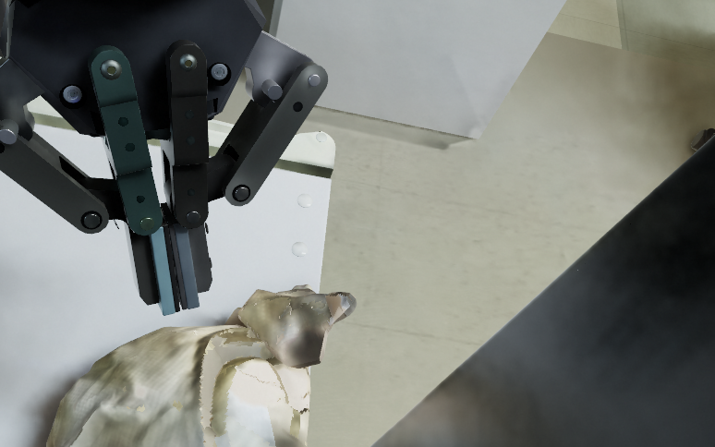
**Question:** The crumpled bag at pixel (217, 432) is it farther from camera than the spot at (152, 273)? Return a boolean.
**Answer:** True

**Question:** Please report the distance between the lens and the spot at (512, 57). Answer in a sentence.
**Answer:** That's 141.7cm.

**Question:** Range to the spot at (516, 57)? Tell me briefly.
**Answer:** 141.6cm.

